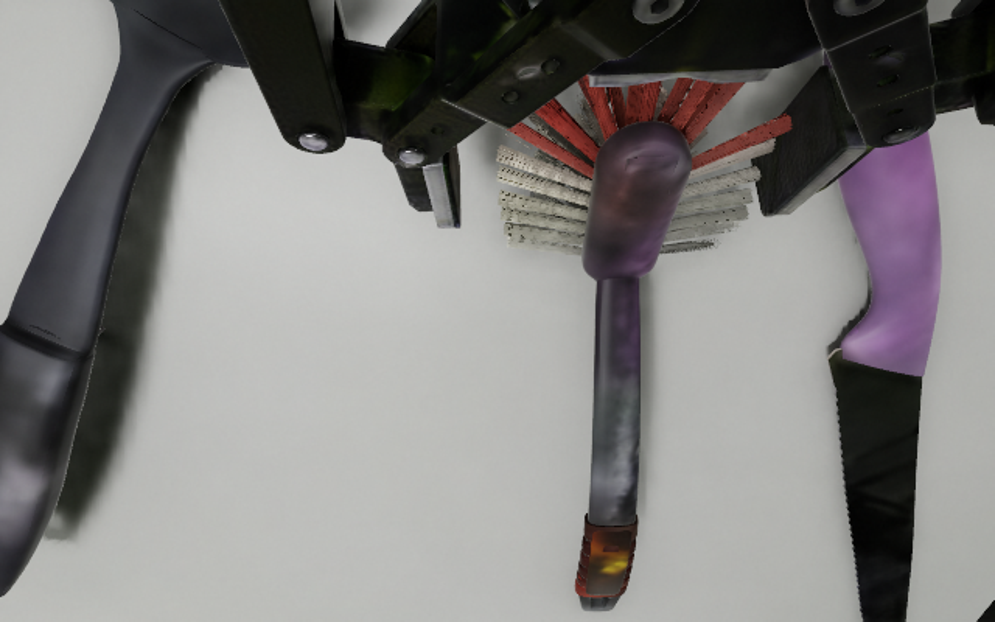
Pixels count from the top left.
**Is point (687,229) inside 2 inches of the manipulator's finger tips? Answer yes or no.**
yes

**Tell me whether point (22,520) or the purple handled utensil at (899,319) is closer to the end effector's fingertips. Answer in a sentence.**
Of point (22,520) and the purple handled utensil at (899,319), the one with less distance to the fingertips is the purple handled utensil at (899,319).

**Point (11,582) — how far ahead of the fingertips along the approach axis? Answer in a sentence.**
Moving straight along its axis, the tool tip reaches the level of point (11,582) after 3.5 inches.

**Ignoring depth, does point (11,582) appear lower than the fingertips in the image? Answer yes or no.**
Yes.

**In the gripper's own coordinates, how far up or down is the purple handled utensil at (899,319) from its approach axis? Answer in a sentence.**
The up/down move of the end effector in its own frame that lines it up with the purple handled utensil at (899,319) is 1.0 inches down.

